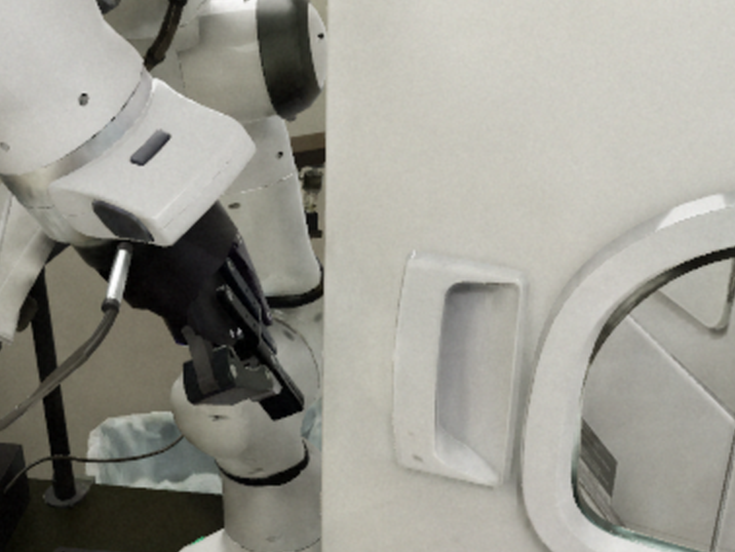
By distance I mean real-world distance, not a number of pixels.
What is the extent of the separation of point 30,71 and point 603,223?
0.290m

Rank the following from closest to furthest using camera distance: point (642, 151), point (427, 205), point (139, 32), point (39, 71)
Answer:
point (39, 71) < point (642, 151) < point (427, 205) < point (139, 32)

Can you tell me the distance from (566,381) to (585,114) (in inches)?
5.55

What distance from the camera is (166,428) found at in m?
2.346

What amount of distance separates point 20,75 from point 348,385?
0.287m

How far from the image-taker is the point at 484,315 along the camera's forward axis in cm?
66.4

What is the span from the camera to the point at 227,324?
24.54 inches

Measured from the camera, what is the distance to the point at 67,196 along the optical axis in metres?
0.528

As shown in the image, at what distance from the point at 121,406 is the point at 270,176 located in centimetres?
144.3

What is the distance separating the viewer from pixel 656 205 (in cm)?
60.0

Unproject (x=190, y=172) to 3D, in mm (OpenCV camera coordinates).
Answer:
(-76, -45, 511)

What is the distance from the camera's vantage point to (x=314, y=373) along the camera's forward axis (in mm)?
1140

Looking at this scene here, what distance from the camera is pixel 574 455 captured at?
67.1 centimetres

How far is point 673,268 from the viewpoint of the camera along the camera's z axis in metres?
0.610

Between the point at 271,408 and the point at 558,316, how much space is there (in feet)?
0.562

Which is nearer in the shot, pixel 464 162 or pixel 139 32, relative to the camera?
pixel 464 162

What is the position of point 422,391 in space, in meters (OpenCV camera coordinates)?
(0.031, 0.065, 0.679)

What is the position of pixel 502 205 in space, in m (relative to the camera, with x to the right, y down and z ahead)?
(0.068, -0.036, 0.625)

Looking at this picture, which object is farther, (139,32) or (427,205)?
(139,32)

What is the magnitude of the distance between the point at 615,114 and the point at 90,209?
0.828ft

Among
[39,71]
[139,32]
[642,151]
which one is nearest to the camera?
[39,71]

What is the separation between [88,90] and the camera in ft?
1.698

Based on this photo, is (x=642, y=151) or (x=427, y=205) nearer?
(x=642, y=151)
